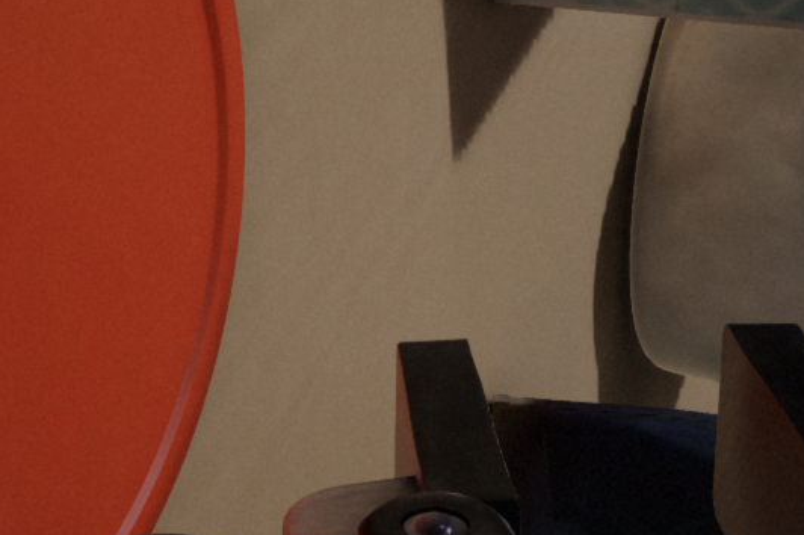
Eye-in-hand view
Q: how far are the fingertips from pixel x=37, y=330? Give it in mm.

Approx. 115 millimeters

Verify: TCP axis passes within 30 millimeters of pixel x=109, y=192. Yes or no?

No

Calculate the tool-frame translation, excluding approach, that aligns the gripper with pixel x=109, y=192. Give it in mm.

59 millimeters to the left / 10 millimeters down

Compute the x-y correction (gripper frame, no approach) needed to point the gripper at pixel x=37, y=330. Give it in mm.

69 millimeters to the left / 26 millimeters down

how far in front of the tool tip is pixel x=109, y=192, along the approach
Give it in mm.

Approx. 108 millimeters

